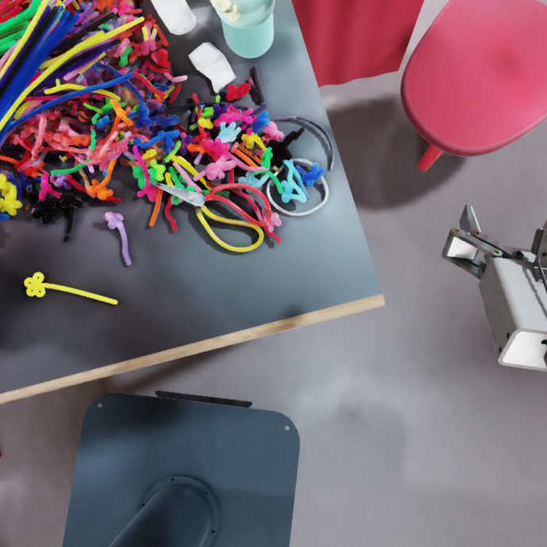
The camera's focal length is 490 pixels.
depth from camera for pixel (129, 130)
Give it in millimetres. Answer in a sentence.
The camera is 754mm from pixel (129, 130).

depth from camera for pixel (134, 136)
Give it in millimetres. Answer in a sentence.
The camera is 715mm from pixel (134, 136).

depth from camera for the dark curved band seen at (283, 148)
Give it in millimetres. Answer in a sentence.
The camera is 736mm from the dark curved band seen at (283, 148).

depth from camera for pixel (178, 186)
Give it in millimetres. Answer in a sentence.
The camera is 737mm from pixel (178, 186).

